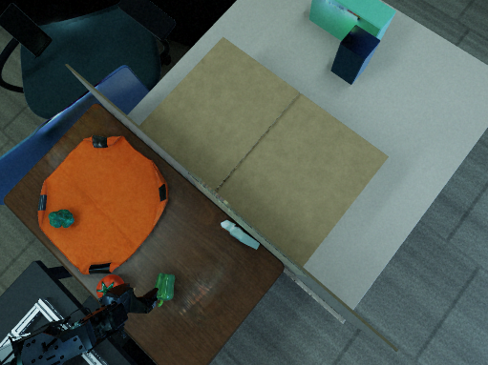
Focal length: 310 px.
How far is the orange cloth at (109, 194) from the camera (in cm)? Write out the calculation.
True size ≈ 30.2 cm
Opposite edges: (57, 247), (146, 158)
Size in pixels = √((146 - 57)² + (247 - 158)²) = 126 px
Distance from the camera = focal length · true size / size in pixels = 310 · 30.2 / 126 = 74.3 cm
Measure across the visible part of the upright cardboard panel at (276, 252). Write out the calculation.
True size ≈ 85.3 cm
Opposite edges: (87, 89), (383, 344)
Size in pixels = √((383 - 87)² + (344 - 89)²) = 391 px
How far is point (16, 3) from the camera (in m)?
1.041
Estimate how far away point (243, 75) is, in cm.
78.0
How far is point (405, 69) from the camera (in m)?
0.937
